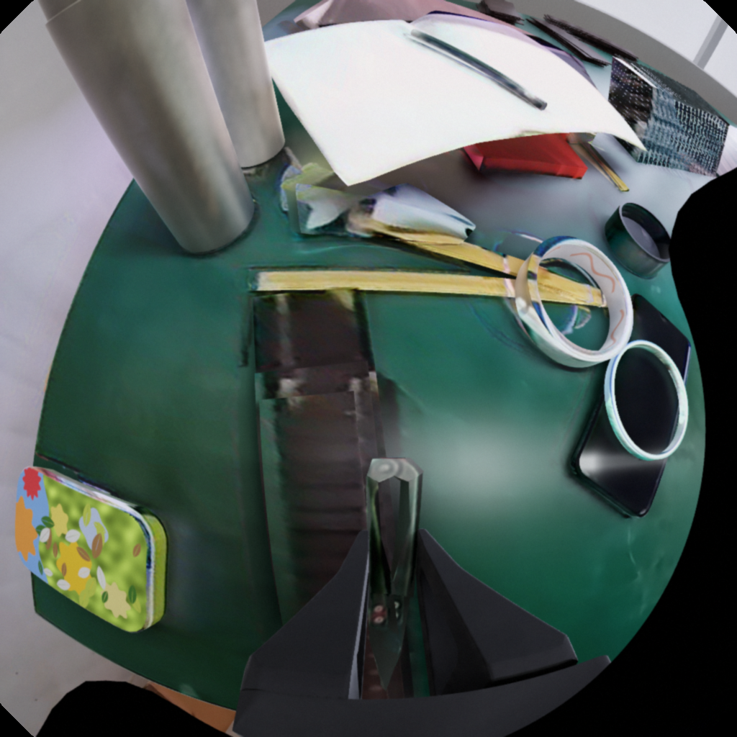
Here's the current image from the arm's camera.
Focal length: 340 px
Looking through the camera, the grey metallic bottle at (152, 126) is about 11.8 centimeters away.
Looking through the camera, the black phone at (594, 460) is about 16.9 centimeters away.
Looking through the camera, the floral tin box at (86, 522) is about 14.3 centimeters away.
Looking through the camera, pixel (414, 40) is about 22.3 centimeters away.
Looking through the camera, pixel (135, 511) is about 15.3 centimeters away.
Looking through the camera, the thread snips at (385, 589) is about 10.9 centimeters away.
